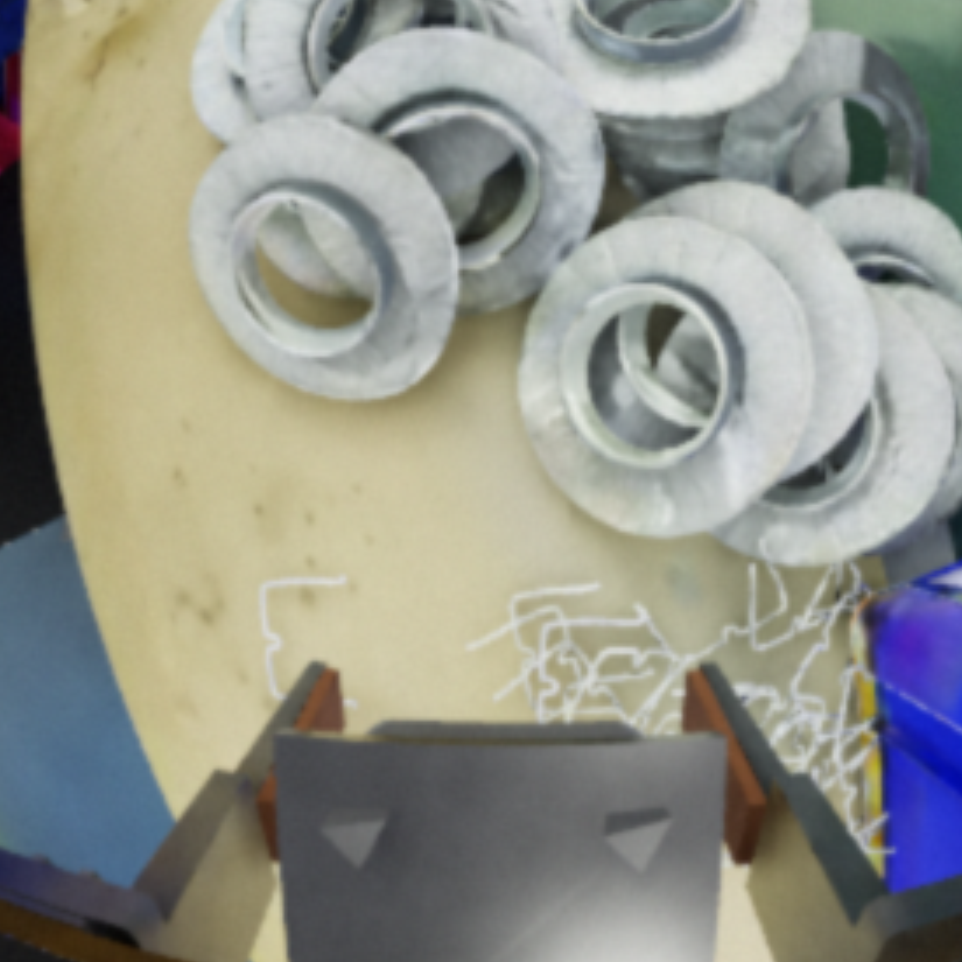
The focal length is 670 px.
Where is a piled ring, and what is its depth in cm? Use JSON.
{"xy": [687, 274], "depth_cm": 24.2}
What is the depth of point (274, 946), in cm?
29.6
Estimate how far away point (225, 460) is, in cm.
30.0
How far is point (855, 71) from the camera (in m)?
0.23
